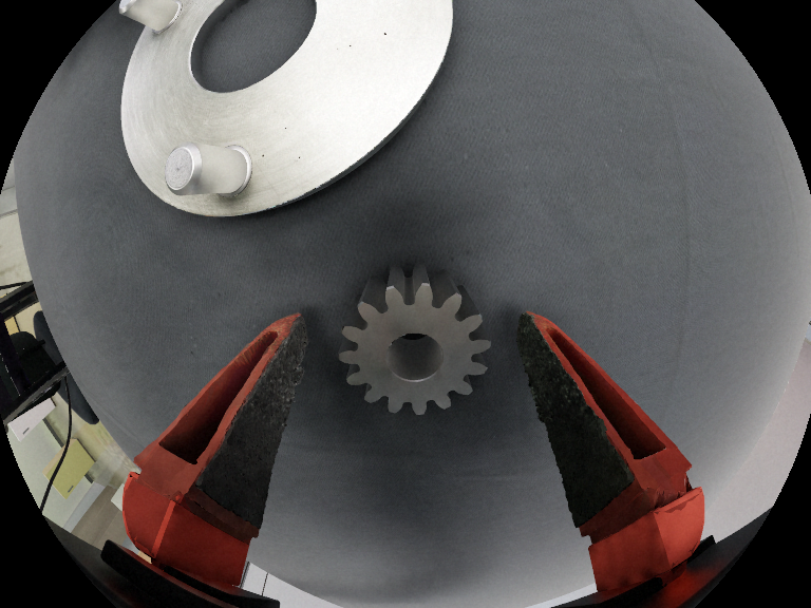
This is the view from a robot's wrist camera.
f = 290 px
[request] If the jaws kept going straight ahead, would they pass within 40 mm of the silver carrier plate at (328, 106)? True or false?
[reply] false
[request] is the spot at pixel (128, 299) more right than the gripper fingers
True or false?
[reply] false
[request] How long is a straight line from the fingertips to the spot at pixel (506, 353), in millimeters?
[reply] 43 mm
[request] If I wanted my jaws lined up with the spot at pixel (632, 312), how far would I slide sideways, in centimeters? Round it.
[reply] 10 cm right
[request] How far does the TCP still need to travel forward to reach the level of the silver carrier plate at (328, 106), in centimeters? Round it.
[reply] 2 cm
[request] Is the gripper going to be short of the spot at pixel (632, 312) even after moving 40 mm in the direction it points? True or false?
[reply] false
